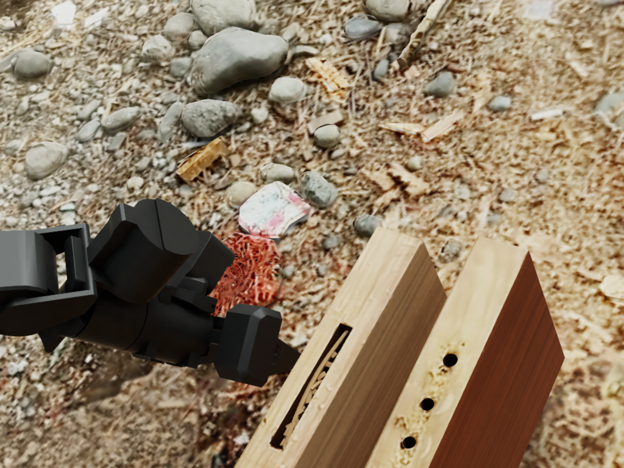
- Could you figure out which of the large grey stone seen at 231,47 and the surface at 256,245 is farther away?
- The large grey stone seen at 231,47.
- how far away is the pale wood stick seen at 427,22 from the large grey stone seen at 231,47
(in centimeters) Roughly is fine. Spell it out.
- Twenty-four centimetres.
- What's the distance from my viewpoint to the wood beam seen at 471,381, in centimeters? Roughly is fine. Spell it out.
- Seventy-six centimetres.
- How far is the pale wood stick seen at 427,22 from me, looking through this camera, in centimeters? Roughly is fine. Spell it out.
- One hundred twenty-eight centimetres.
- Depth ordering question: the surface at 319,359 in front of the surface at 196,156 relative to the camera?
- Yes.
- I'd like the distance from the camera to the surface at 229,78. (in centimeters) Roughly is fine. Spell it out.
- One hundred thirty-two centimetres.
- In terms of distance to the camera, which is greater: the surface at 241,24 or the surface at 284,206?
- The surface at 241,24.
